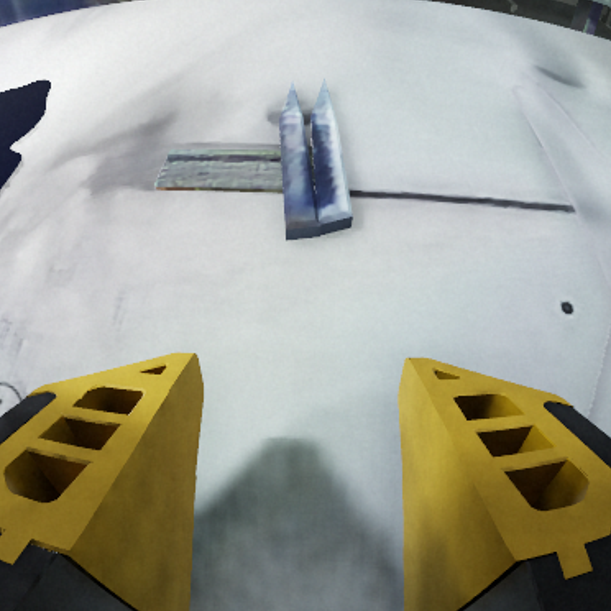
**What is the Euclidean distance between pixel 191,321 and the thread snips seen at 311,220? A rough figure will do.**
Looks like 0.05 m.

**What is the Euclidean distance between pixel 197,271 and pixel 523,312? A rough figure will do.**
Looks like 0.11 m.

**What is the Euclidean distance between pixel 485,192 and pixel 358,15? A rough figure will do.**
Looks like 0.20 m.

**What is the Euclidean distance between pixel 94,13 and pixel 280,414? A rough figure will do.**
Looks like 0.39 m.

